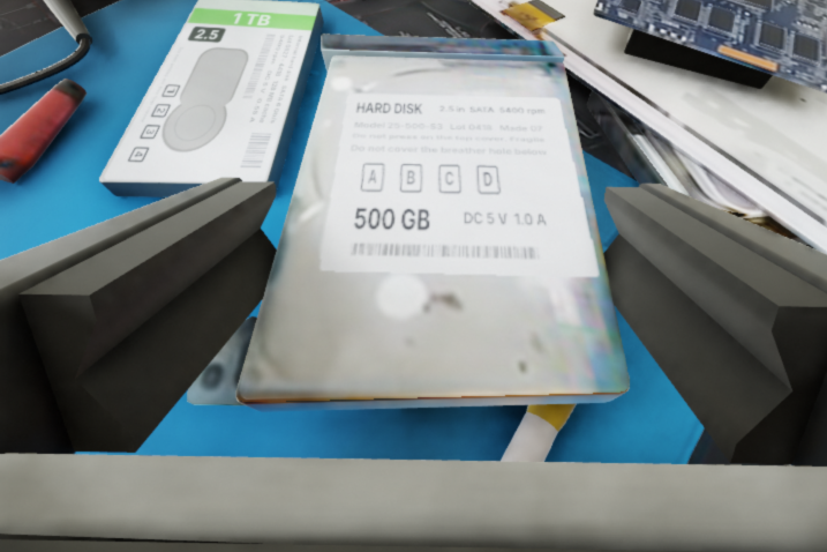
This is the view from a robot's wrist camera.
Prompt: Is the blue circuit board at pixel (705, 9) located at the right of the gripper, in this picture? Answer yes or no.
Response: Yes.

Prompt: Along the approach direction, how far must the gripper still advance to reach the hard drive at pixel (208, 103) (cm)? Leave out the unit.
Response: 7.0

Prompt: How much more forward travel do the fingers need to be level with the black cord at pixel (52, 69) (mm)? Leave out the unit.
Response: 89

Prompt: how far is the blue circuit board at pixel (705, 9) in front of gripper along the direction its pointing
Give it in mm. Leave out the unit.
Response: 69

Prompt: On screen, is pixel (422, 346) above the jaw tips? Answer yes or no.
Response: No.

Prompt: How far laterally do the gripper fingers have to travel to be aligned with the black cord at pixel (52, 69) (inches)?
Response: left by 6.4

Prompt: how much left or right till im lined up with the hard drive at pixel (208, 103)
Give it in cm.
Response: left by 9.1

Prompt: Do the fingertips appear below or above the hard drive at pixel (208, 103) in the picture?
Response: Below.

